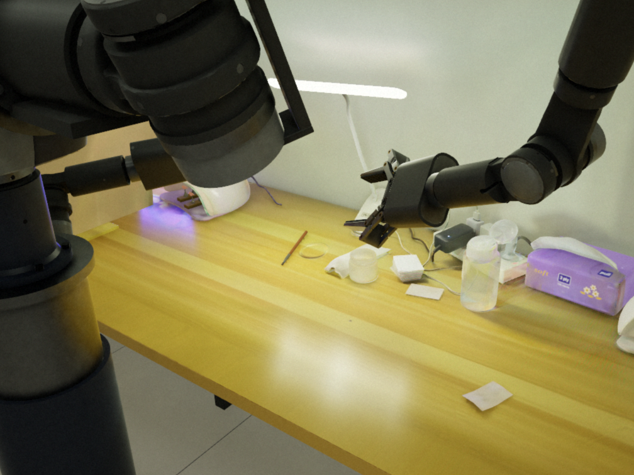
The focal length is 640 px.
Has the white paper rectangle seen at 493,392 got more than 40 cm of space between it and the camera? -> yes
I'm trying to tell which is farther from the camera, the frosted jar seen at 359,267 or the point at 113,2. -> the frosted jar seen at 359,267
How far into the scene is the point at 144,75, counting from the camera? No need to be exact. -> approx. 43 cm
From this vantage point, how far off is the point at 88,122? No need to be exact. -> approx. 52 cm
